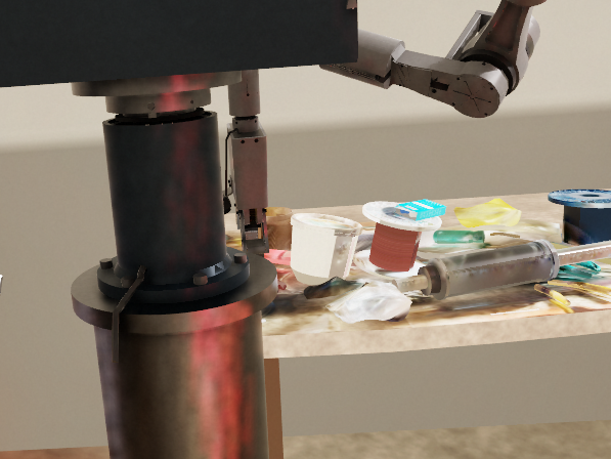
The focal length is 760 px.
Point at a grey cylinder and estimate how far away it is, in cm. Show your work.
Position in the image: (456, 279)
Opposite edges: (509, 247), (516, 285)
Size in the image = √((516 - 509)² + (285 - 247)²) = 39 px
Actual size ≈ 5.8 cm
Distance = focal length · actual size / size in the image = 760 · 5.8 / 39 = 113.0 cm
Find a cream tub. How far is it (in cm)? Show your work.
Position in the image: (324, 254)
Opposite edges: (290, 251), (351, 260)
Size in the image = √((351 - 290)² + (260 - 251)²) = 62 px
Actual size ≈ 10.0 cm
Distance = focal length · actual size / size in the image = 760 · 10.0 / 62 = 122.6 cm
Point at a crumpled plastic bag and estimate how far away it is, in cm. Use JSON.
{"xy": [360, 299], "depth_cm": 103.6}
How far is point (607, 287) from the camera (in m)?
1.097
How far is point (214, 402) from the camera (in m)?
0.562
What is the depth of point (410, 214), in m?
1.221
